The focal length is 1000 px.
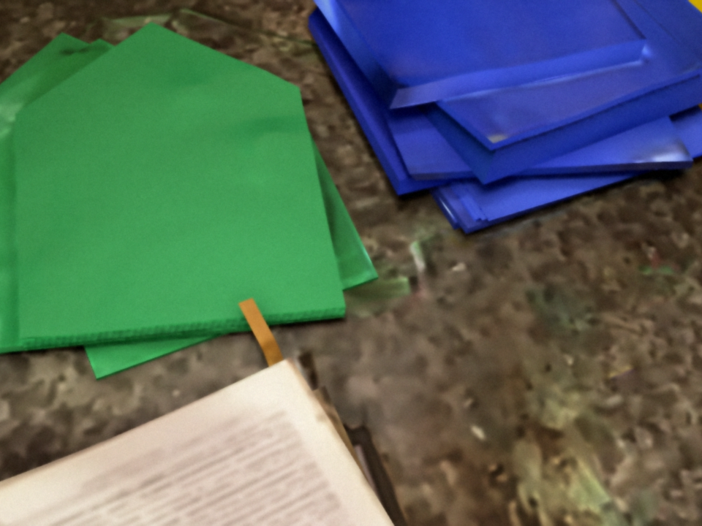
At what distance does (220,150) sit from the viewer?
45.5 centimetres

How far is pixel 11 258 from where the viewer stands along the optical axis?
42.4 centimetres

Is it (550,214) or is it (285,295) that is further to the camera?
(550,214)

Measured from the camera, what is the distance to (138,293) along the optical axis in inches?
15.96

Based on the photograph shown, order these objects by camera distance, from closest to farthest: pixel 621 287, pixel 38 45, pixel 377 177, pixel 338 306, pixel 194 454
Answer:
pixel 194 454, pixel 338 306, pixel 621 287, pixel 377 177, pixel 38 45

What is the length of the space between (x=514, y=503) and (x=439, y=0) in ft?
0.756

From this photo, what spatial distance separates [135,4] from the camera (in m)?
0.540

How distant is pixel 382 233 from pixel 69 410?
0.507 feet

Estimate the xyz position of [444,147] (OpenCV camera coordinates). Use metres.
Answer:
(0.041, -0.050, 0.438)

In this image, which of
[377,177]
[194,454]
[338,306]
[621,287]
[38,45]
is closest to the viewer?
[194,454]

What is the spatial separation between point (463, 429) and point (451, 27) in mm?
180

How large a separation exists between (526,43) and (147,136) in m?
0.175

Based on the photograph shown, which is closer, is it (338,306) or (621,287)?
(338,306)

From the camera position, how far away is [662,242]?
1.498 ft

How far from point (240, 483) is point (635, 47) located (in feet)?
0.840

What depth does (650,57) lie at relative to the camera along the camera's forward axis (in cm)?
44.3

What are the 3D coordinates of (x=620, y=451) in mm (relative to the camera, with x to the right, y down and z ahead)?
(106, 74, 391)

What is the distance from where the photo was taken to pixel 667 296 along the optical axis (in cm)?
43.8

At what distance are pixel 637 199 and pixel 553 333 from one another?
9.2cm

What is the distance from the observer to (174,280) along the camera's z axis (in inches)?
16.15

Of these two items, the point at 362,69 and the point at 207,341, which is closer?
the point at 207,341

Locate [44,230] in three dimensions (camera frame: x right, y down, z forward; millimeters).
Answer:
(-128, -14, 423)

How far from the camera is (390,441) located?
0.389m
